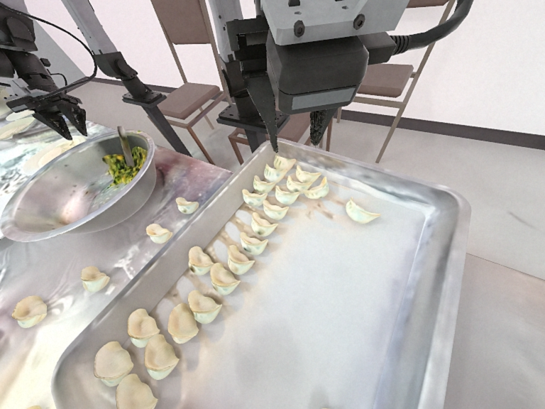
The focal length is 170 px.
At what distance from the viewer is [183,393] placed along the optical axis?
0.676 feet

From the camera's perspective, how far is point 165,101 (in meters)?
1.123

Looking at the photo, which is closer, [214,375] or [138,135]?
[214,375]

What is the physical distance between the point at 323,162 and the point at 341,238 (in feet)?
0.491

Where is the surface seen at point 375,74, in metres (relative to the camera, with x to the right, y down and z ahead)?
(0.540, -0.677, 0.896)

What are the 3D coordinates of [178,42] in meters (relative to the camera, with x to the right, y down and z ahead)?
(-0.598, -1.032, 1.090)

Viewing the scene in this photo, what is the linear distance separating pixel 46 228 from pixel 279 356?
1.569ft

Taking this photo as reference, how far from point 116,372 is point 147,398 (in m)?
0.052

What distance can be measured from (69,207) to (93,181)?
3.18 inches

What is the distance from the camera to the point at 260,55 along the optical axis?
12.9cm

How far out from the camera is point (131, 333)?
22.4 cm

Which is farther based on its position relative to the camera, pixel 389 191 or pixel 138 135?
pixel 138 135

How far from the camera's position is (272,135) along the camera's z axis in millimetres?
168

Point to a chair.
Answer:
(384,79)

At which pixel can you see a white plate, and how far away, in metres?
(30, 169), 0.542 metres

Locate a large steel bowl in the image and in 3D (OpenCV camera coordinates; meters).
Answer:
[59, 197], at (-0.488, -0.017, 0.393)

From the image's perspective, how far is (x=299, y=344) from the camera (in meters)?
0.214

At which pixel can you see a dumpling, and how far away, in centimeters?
(358,213), 27.4 centimeters

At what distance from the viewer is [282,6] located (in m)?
0.071

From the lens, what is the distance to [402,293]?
0.737 feet
